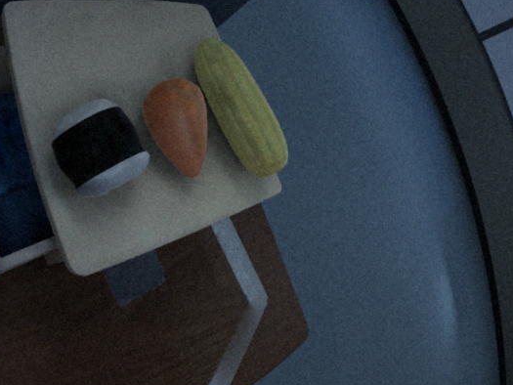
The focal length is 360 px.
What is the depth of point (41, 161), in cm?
15.0
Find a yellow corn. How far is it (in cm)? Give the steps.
Pixel: (254, 140)
Opposite edges: (201, 41), (276, 171)
Size in pixels = √((276 − 201)² + (171 − 41)²) = 150 px
Actual size ≈ 9.0 cm
Distance = focal length × actual size ÷ size in pixels = 360 × 9.0 ÷ 150 = 21.6 cm
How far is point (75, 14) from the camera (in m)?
0.18
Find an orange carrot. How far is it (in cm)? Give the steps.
Pixel: (169, 103)
Opposite edges: (174, 79), (174, 166)
Size in pixels = 166 − 79 = 87 px
Actual size ≈ 4.4 cm
Distance = focal length × actual size ÷ size in pixels = 360 × 4.4 ÷ 87 = 18.2 cm
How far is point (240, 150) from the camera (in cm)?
20.6
